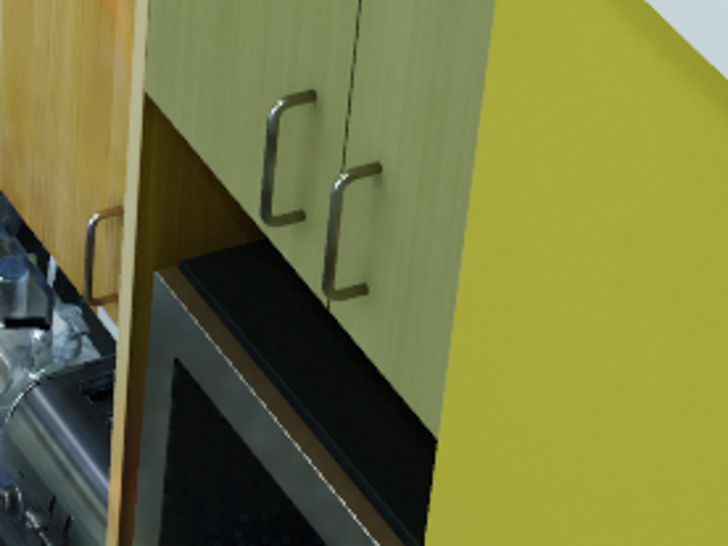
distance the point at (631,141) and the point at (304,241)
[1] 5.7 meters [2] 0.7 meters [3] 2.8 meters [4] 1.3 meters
[2]
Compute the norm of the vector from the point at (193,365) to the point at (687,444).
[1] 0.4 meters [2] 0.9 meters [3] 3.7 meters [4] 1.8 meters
[2]
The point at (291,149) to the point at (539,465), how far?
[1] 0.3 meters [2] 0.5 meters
[2]
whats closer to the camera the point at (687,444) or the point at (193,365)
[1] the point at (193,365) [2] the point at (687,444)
[2]
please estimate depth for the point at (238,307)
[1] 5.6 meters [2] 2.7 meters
[2]
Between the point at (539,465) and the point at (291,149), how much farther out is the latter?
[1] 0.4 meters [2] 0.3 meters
[1]
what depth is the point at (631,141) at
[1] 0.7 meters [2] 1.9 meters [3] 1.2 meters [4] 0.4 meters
[2]
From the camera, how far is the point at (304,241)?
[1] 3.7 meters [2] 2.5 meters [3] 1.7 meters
[2]
